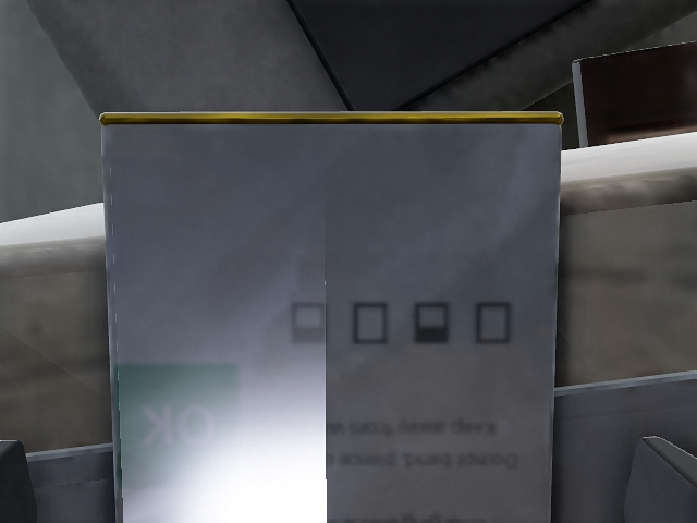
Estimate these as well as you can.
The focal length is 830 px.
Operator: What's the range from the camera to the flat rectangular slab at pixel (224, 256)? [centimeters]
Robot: Approximately 11.8 centimeters
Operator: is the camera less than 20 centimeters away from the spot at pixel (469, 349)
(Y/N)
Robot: Y
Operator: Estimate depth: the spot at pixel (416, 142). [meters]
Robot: Approximately 0.118 meters
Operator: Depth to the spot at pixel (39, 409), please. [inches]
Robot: Approximately 5.1 inches
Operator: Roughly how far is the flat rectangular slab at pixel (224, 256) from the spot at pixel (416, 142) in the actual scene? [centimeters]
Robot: Approximately 3.2 centimeters
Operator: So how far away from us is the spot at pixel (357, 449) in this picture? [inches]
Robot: Approximately 4.9 inches
